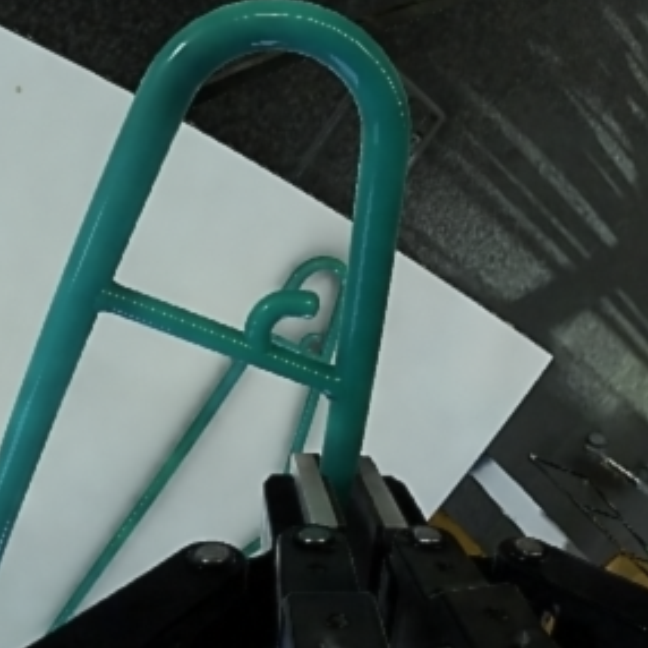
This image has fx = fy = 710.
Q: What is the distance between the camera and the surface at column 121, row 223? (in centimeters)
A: 11.5 cm
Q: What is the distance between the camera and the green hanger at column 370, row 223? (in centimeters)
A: 12.3 cm
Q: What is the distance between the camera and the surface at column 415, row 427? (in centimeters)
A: 55.5 cm
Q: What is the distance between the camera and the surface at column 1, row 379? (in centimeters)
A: 36.8 cm
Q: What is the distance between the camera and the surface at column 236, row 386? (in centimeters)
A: 45.1 cm
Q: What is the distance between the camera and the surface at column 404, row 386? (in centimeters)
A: 52.5 cm
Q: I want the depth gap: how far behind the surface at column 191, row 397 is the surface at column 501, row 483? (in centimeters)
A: 16.3 cm
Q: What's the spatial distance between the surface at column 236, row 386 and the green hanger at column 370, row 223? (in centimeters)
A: 33.8 cm
